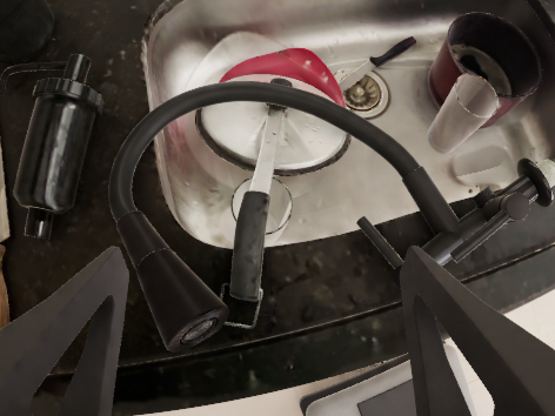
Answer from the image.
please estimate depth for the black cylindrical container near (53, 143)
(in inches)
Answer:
11.1 in
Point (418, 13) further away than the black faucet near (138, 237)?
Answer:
yes
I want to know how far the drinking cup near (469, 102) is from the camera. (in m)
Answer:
0.465 m
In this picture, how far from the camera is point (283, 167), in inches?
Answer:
16.2 in
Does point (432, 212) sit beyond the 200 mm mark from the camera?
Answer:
yes
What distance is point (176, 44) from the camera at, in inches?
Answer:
18.3 in
